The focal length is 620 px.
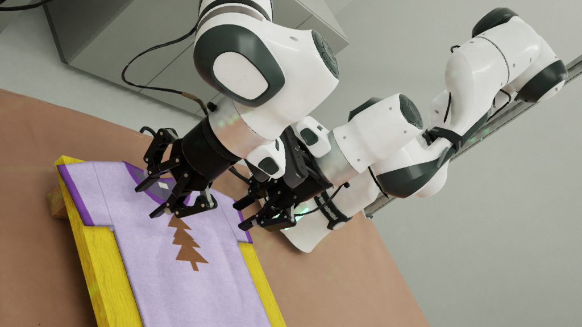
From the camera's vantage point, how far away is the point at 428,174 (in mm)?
1077

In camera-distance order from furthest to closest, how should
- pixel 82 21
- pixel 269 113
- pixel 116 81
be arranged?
1. pixel 116 81
2. pixel 82 21
3. pixel 269 113

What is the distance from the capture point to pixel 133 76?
2767 millimetres

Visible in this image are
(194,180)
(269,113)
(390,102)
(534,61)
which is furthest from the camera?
(534,61)

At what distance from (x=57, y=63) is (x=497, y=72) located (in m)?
1.98

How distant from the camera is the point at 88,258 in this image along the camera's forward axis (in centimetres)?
84.4

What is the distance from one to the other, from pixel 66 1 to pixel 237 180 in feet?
5.11

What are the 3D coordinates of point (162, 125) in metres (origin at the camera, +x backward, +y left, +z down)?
(-2.960, 0.615, -0.183)

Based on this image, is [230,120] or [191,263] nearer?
[230,120]

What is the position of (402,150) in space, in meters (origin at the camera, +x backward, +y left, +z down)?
(-1.070, -0.192, -0.023)

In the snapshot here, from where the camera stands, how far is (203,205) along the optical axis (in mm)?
858

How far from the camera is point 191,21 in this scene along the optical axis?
2.63 meters

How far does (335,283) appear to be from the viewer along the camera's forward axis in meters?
1.60

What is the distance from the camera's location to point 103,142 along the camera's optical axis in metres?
1.16

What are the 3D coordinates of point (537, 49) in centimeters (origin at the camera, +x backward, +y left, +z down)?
(-116.8, -46.6, -21.5)

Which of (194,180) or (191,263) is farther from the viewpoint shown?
(191,263)

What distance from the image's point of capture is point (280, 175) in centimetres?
85.3

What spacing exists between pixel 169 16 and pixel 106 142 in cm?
150.0

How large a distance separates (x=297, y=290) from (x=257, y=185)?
0.39 metres

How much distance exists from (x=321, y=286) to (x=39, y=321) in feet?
2.74

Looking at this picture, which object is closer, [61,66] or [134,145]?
[134,145]

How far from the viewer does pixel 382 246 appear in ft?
6.83

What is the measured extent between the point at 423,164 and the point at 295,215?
0.913 feet
